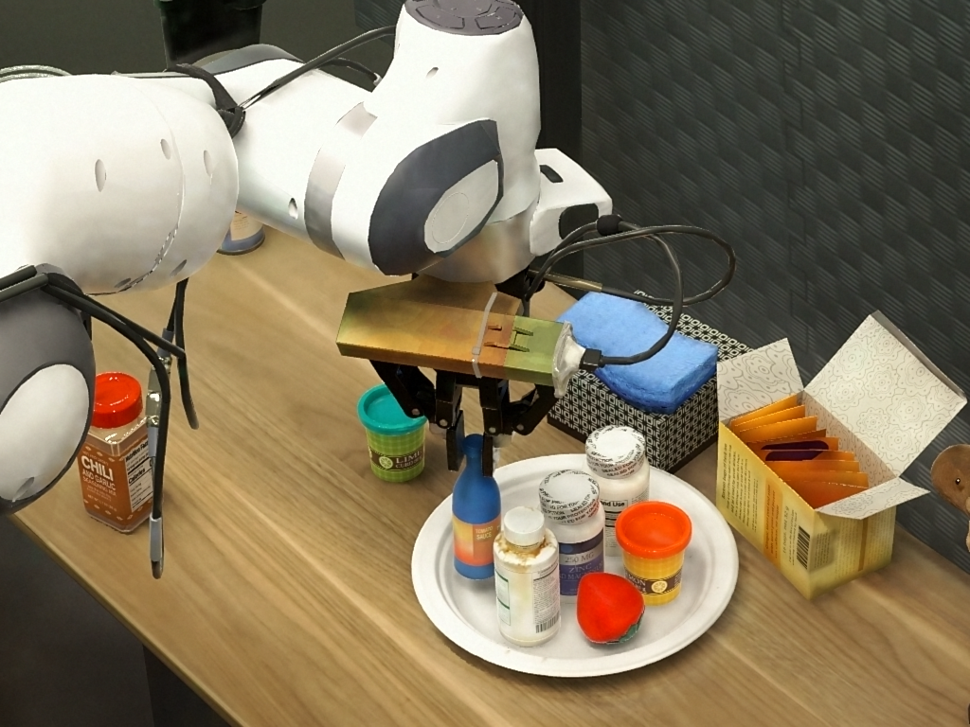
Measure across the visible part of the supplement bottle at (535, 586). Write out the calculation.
Actual span: about 4.1 cm
Opposite edges: (496, 588), (559, 586)
Apparent span = sqrt((559 - 496)^2 + (588 - 586)^2) = 63 px
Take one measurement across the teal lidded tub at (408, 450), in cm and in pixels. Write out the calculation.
Actual span: about 3.8 cm
Opposite edges: (369, 455), (424, 452)
Apparent span = sqrt((424 - 369)^2 + (455 - 452)^2) = 55 px
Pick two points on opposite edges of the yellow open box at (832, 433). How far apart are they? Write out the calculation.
Actual span: about 17.4 cm
Opposite edges: (738, 530), (916, 348)
Apparent span = sqrt((916 - 738)^2 + (530 - 348)^2) = 255 px
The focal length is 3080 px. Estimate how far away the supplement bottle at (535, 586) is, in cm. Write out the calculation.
Distance = focal length * actual span / apparent span = 3080 * 4.1 / 63 = 200.4 cm
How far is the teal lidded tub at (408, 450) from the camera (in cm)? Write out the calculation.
Distance = focal length * actual span / apparent span = 3080 * 3.8 / 55 = 212.8 cm
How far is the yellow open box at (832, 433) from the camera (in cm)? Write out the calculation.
Distance = focal length * actual span / apparent span = 3080 * 17.4 / 255 = 210.2 cm
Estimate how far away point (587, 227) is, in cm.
181.7
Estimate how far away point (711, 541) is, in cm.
207.0
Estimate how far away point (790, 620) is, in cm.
203.6
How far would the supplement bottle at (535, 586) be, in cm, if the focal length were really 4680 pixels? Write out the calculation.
Distance = focal length * actual span / apparent span = 4680 * 4.1 / 63 = 304.6 cm
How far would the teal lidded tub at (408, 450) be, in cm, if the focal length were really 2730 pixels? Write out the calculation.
Distance = focal length * actual span / apparent span = 2730 * 3.8 / 55 = 188.6 cm
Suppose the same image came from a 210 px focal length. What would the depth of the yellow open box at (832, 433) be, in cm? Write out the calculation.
Distance = focal length * actual span / apparent span = 210 * 17.4 / 255 = 14.3 cm
